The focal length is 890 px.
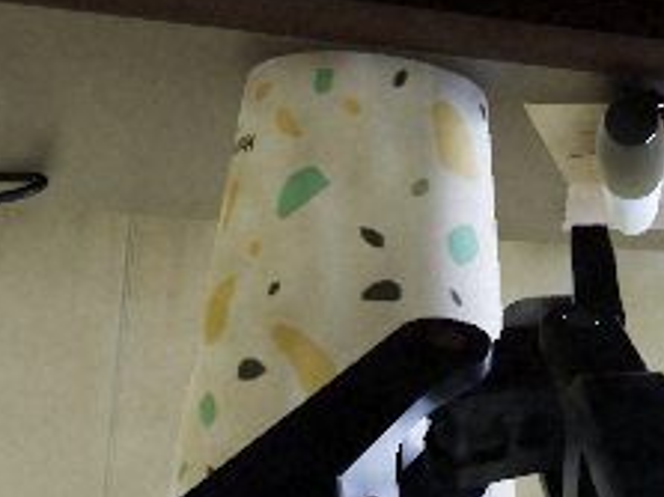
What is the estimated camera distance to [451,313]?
0.196 metres

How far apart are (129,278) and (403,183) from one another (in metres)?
0.311

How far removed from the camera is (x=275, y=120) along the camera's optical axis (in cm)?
20.8

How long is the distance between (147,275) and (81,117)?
20.7 centimetres

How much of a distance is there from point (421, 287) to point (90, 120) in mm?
138

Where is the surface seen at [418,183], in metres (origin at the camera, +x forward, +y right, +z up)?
(0.199, 0.020, 0.015)

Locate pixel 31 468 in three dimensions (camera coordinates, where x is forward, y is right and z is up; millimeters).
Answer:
(474, -137, -105)

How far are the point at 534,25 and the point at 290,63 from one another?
56mm

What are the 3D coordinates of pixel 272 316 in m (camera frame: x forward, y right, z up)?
(0.194, -0.011, -0.014)

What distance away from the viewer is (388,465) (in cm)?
10.4

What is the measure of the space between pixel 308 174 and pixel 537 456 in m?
0.096

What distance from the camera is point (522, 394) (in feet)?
0.385

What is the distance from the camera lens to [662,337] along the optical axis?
484mm

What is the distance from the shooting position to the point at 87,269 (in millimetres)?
486

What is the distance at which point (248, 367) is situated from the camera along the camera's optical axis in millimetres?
194

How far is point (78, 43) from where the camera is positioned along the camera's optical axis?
0.221 m

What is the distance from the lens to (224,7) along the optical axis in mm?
197
